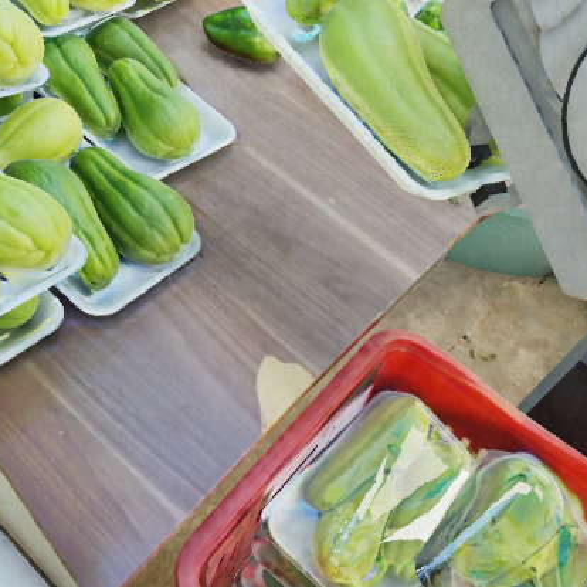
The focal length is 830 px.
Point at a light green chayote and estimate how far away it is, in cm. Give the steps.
Pixel: (365, 33)
Endpoints: (354, 110), (429, 73)
Size in the image = √((429 − 354)² + (110 − 73)²) = 84 px
Physical size ≈ 5.0 cm
Depth = focal length × physical size / size in the image = 830 × 5.0 / 84 = 49.4 cm
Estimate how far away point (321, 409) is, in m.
0.705
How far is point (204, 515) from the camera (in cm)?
151.9
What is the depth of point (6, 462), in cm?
55.9
